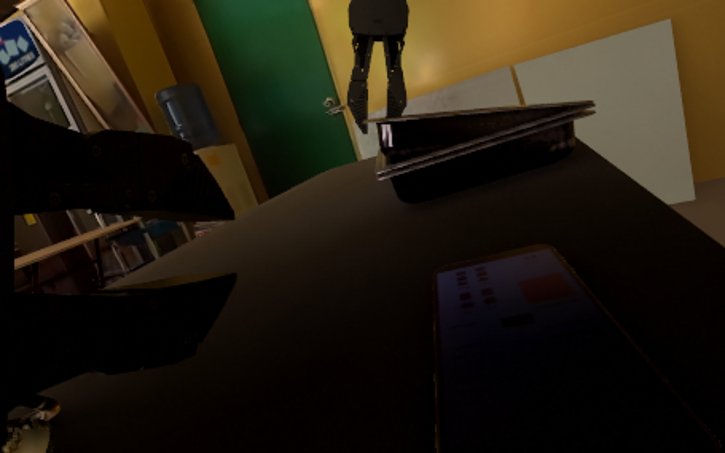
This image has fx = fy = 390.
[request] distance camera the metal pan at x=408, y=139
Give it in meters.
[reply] 0.451 m
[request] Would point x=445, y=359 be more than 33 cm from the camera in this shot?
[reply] No
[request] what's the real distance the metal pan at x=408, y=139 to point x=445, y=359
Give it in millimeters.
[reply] 325 mm
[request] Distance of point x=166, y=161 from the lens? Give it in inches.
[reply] 5.7 in
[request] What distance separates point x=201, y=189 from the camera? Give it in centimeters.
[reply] 16.8 cm
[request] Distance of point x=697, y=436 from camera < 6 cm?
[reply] No
